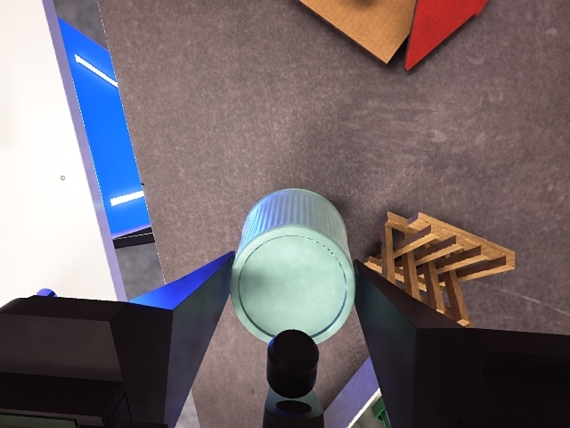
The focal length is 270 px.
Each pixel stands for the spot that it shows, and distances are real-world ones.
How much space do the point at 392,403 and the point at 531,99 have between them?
0.306m

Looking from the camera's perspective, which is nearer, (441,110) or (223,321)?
(441,110)

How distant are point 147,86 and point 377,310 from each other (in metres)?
0.285

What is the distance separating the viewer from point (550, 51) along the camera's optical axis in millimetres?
249

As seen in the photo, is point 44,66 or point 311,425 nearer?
point 311,425

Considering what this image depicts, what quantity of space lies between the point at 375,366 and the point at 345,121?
21.9 centimetres

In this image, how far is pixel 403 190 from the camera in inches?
10.59

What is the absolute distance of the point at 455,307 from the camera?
0.213 meters

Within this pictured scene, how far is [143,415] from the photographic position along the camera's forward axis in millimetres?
72

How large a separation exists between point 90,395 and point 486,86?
342 mm

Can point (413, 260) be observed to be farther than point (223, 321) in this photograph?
No

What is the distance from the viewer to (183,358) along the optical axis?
0.296 feet

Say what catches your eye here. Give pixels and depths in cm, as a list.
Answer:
- blue cup (293, 285): 11.7 cm
- rack (419, 227): 20.8 cm

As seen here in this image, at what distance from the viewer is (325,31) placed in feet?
0.833

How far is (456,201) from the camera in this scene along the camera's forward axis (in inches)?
10.57

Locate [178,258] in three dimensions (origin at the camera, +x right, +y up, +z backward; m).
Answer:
(-0.112, -0.046, -0.286)

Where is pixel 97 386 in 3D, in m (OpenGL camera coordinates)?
(-0.042, -0.038, -0.060)

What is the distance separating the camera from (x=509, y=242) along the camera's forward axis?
27.1 cm
